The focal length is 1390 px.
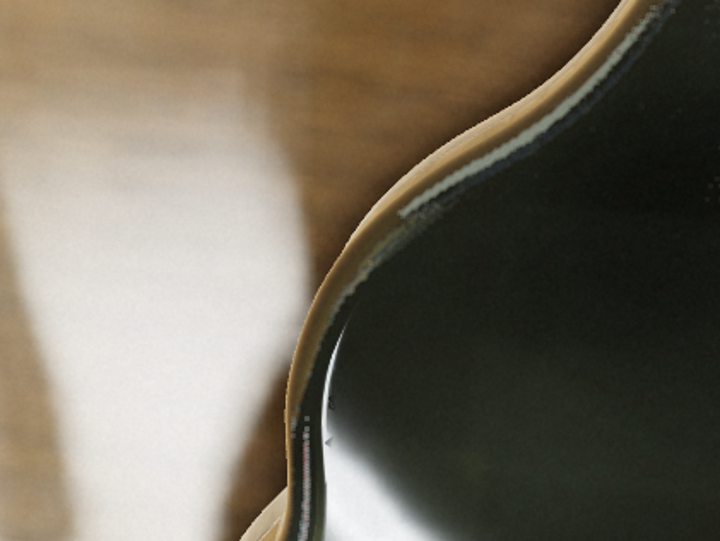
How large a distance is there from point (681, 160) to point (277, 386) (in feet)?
0.124

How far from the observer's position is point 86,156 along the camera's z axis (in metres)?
0.098

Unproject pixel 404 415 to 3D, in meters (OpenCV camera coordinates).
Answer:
(0.003, 0.009, 0.085)

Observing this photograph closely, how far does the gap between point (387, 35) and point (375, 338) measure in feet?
0.071

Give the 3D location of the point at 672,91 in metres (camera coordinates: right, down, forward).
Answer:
(0.018, -0.010, 0.077)

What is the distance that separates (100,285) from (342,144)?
2.1cm

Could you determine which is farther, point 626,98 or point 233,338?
point 233,338

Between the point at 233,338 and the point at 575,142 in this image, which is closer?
the point at 575,142

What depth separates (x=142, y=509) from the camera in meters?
0.108

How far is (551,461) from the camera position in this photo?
85mm

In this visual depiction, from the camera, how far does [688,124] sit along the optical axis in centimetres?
7.8

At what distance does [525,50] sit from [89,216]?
0.033m

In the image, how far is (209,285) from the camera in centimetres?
10.0

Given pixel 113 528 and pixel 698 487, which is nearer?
pixel 698 487

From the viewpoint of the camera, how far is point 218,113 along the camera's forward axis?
96 millimetres

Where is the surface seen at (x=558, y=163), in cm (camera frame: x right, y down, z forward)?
(1.1, -0.6, 7.9)

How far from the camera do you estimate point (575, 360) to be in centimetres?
8.3

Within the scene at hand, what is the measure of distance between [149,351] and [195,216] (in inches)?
0.45

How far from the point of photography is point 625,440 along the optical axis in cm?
8.4

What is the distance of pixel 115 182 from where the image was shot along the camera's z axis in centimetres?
9.8

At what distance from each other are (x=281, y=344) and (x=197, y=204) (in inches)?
0.47
